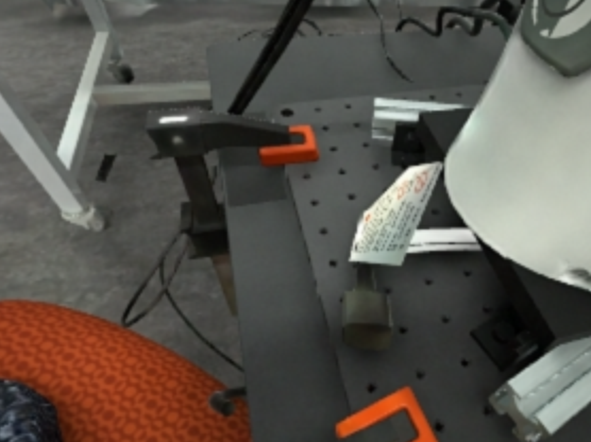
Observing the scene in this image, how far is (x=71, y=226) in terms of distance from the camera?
4.273 feet

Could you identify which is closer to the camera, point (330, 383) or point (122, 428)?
point (330, 383)

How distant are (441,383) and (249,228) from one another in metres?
0.153

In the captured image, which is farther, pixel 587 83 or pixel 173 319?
pixel 173 319

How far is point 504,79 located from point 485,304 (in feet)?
0.382

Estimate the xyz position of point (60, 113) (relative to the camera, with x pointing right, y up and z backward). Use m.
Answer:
(-0.839, 0.376, -1.686)

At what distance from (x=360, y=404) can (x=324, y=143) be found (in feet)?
0.637

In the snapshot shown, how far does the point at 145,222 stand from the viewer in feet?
4.261

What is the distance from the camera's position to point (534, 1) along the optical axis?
0.149 meters

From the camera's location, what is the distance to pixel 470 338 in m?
0.193

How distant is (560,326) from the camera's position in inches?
6.10

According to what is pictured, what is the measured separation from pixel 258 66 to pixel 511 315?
205 millimetres

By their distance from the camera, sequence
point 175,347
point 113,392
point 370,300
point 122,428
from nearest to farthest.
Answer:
point 370,300, point 122,428, point 113,392, point 175,347

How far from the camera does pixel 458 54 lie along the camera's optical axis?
0.415 m

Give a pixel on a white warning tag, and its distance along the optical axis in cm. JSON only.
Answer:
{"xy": [400, 209], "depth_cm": 18.4}

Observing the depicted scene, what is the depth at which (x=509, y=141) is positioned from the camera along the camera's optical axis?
0.168 metres

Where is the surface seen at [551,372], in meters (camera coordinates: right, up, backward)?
(0.112, -0.067, -0.151)

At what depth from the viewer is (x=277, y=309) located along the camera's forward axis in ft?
0.744
